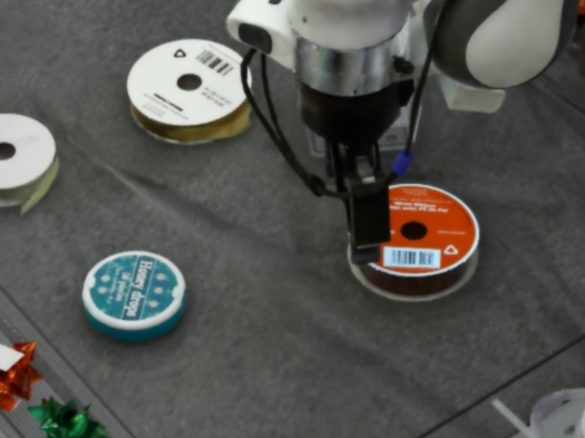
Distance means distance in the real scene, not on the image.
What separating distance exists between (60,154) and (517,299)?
389 mm

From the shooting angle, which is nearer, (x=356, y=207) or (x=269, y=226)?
(x=356, y=207)

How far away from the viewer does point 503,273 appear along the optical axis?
2.591 metres

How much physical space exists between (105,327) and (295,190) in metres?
0.209

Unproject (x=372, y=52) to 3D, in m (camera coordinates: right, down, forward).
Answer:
(0.056, -0.116, 2.382)

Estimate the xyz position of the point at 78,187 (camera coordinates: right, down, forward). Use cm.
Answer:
(-16.8, -2.4, 266.2)

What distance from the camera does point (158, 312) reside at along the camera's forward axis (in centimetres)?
254.3

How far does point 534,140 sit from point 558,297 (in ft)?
0.561

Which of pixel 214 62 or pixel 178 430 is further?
pixel 214 62

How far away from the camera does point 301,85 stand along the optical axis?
2.446 meters

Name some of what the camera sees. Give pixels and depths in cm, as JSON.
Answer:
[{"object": "green gift bow", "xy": [72, 425], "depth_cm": 244.5}, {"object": "ribbon spool", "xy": [182, 84], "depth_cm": 272.9}]

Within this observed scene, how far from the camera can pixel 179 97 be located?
269.9cm

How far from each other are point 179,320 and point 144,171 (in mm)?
161

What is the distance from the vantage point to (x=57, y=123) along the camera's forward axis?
2.709 metres

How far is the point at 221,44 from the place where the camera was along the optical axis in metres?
2.772

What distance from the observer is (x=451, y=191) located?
2651mm

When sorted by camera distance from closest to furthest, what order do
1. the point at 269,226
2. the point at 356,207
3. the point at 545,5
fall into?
1. the point at 545,5
2. the point at 356,207
3. the point at 269,226

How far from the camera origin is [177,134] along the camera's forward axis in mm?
2688
